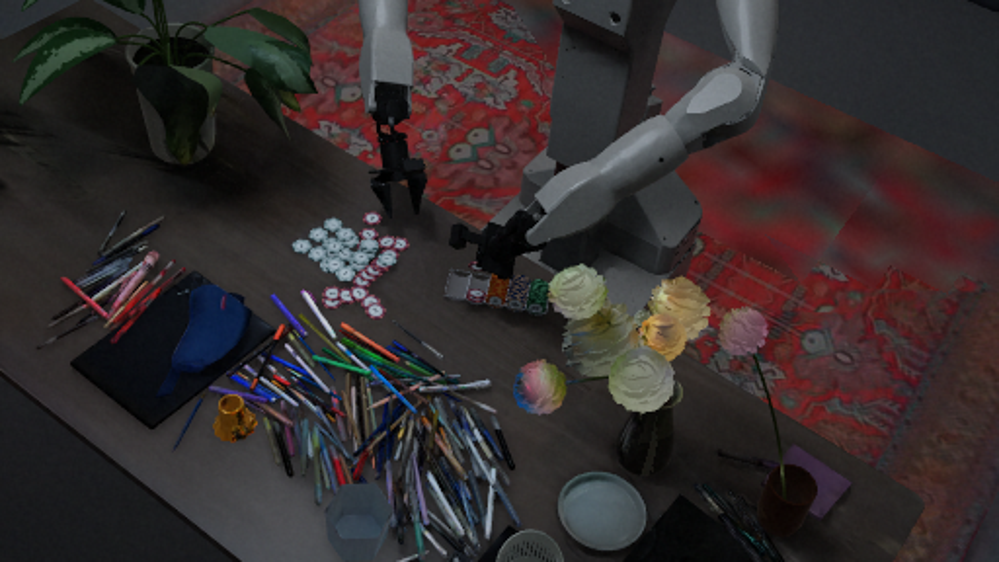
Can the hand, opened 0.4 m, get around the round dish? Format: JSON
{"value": true}
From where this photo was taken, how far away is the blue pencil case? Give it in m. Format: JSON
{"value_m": 2.2}
